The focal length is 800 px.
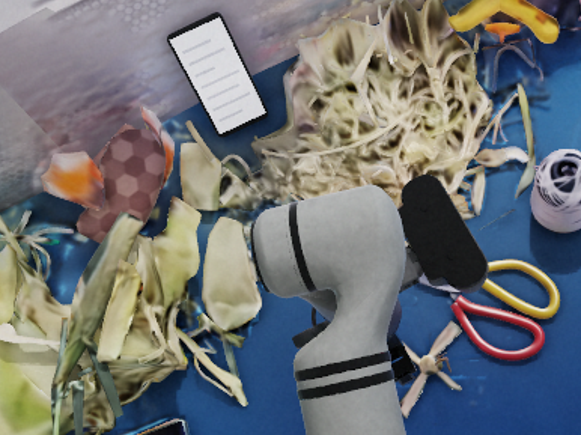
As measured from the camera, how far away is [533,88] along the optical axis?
1.001m

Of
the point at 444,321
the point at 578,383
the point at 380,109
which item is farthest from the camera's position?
the point at 380,109

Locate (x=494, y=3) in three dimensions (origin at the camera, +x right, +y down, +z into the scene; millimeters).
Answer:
(263, -276, 1003)

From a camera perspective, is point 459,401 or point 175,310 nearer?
point 459,401

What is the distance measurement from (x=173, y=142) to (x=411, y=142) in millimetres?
319

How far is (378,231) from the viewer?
463 millimetres

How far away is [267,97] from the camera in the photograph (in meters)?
1.085

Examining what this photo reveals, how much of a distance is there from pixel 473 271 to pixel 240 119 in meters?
0.543

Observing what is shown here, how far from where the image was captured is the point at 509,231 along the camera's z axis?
3.065ft

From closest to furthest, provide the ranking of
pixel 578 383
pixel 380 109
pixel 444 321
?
pixel 578 383
pixel 444 321
pixel 380 109

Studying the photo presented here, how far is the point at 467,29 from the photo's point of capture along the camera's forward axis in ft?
3.317

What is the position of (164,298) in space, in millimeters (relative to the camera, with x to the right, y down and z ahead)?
(-147, 95, 964)

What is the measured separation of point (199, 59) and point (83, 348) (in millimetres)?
372

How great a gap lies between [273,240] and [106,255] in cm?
52.1

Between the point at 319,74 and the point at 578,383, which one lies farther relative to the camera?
the point at 319,74

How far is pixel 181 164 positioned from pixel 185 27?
0.594ft

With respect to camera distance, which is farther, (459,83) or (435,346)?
(459,83)

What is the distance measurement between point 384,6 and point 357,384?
0.725 meters

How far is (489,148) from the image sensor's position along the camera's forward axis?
0.982 metres

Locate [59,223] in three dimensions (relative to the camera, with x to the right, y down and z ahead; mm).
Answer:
(-299, 7, 1076)

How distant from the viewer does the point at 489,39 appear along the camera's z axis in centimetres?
104.4

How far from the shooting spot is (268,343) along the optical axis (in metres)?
0.947

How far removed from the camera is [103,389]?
93.2 centimetres
